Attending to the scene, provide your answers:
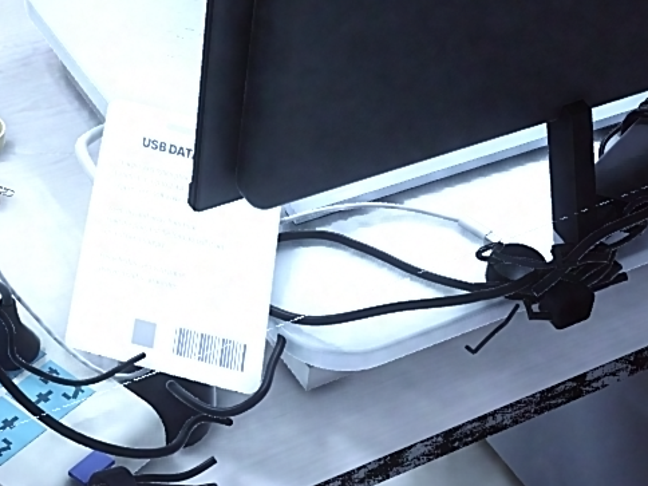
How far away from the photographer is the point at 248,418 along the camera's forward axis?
110.1 cm

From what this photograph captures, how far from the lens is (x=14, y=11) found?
1372 millimetres

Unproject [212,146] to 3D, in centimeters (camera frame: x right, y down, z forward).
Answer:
(-5.9, -5.1, 98.6)

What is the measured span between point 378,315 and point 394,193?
0.449 ft

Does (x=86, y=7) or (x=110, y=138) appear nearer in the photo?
(x=110, y=138)

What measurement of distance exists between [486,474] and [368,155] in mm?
1117

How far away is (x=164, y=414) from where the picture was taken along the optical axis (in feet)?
3.508

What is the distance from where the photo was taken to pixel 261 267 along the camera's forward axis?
1.100m

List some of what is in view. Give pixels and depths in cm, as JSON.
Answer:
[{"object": "thin black cable", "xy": [79, 383], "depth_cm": 103.9}, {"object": "thick black cable", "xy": [122, 451], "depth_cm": 98.1}]

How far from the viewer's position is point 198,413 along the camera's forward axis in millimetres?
1076

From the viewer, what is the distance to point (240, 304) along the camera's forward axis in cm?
108.5

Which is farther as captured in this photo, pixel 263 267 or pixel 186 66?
pixel 186 66

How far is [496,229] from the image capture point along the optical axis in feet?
3.804

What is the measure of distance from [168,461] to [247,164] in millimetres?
195

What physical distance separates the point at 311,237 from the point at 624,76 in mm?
211

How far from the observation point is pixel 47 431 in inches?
40.86

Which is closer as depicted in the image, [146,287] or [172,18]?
[146,287]

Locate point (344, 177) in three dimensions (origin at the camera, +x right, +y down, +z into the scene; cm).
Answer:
(1.1, -3.6, 101.5)
